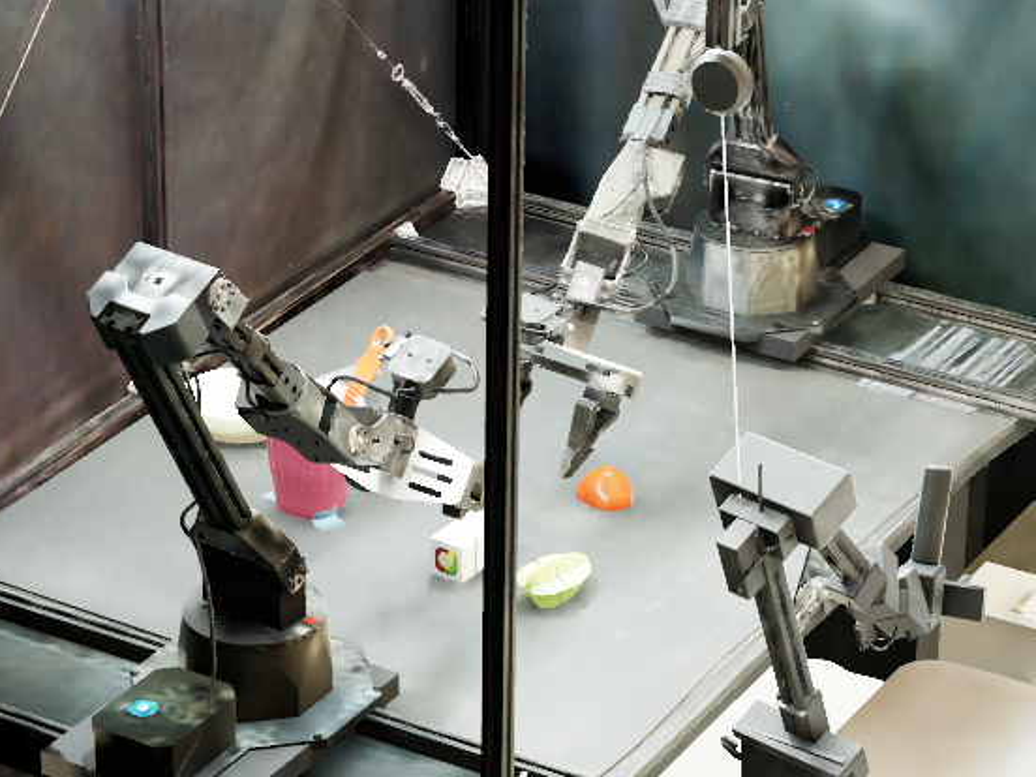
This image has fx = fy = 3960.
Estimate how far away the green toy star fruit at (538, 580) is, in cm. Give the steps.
True size ≈ 4.5 cm
Edge pixels: (529, 564), (553, 606)
Size in the image = sqrt((553 - 529)^2 + (606 - 564)^2) = 48 px
Depth = focal length * true size / size in the image = 3960 * 4.5 / 48 = 371.2 cm
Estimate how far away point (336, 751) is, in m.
3.375
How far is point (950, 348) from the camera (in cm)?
411.0
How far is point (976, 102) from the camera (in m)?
4.098
